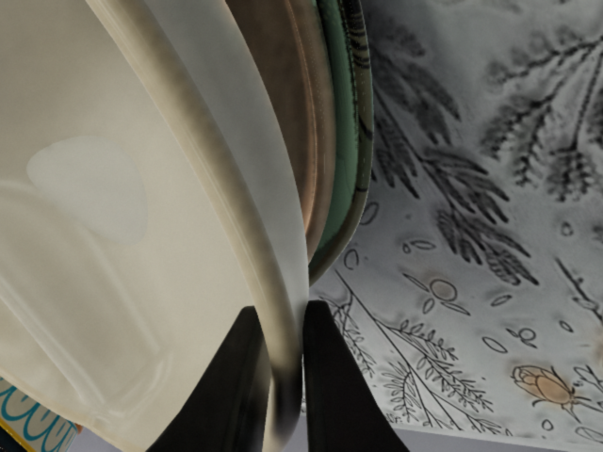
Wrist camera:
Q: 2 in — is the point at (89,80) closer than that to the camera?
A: No
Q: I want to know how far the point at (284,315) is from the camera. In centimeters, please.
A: 6.7 cm
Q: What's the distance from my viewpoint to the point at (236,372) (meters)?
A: 0.071 m
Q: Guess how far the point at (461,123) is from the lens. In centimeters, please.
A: 13.6 cm
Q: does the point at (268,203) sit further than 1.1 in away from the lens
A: Yes
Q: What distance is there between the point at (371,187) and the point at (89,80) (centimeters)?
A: 9.3 cm
